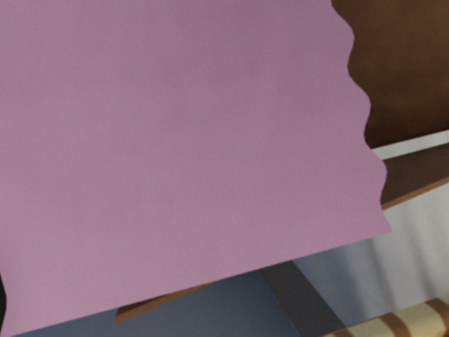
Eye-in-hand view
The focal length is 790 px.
Query: Estimate the left/right move needed to align the gripper with point column 447, row 27. Measure in centimeters. Return JSON. Count right as positive.
Result: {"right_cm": 5.6}
Query: my fingertips and point column 233, row 182, less than 8 centimetres apart? Return JSON.
Result: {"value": true}
Query: Tell me which way, left or right, the TCP should go for point column 157, row 252. Return JSON.
Result: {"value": "left"}
